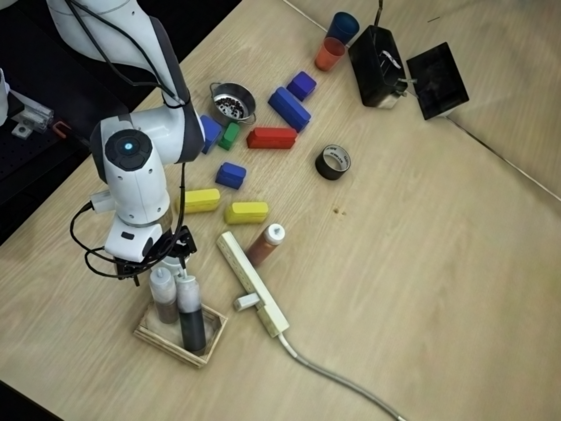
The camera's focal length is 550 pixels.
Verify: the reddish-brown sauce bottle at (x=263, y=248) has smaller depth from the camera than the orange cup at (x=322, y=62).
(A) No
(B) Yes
B

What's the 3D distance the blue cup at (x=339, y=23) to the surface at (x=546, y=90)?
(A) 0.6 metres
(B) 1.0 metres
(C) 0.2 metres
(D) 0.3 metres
B

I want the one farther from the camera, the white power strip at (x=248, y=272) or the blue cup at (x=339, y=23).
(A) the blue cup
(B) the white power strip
A

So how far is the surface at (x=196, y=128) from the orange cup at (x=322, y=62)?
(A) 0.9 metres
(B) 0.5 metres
A

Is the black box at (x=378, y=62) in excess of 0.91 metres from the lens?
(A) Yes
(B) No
A

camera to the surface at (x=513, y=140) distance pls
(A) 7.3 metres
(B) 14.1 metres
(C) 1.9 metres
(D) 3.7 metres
C

